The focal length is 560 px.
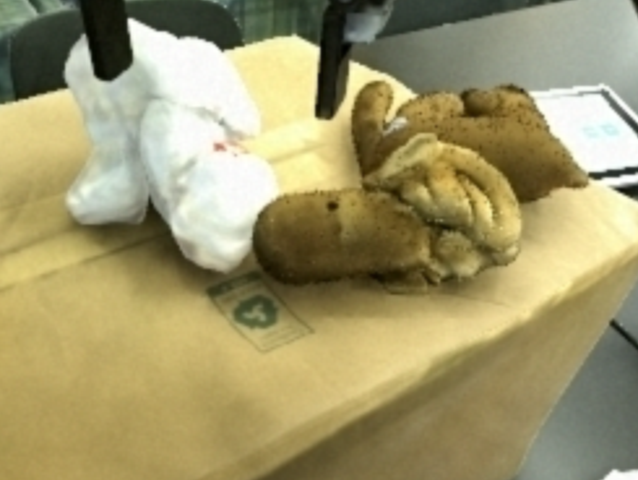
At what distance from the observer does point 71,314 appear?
0.252m

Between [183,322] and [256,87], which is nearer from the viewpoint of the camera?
[183,322]

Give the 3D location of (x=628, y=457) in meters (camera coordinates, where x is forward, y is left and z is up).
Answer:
(0.535, -0.266, -0.195)

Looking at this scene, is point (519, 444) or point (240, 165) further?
point (519, 444)

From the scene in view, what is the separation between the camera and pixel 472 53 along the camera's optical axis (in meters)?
1.281

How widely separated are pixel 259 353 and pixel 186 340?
0.034 metres

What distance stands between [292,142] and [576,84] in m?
0.951

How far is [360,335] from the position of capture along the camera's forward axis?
9.97 inches

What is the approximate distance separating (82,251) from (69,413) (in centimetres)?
10.1

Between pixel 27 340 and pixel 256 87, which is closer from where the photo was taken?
pixel 27 340

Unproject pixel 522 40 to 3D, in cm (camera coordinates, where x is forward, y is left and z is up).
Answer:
(135.7, -42.1, 42.4)

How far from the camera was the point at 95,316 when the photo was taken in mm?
253

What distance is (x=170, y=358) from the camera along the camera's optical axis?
234 mm

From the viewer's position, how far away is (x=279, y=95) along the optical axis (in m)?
0.445

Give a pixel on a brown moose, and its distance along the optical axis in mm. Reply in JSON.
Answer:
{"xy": [430, 168], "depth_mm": 268}

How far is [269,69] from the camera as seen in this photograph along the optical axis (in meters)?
0.480

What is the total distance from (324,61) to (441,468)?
26.9cm

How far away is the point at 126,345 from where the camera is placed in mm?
240
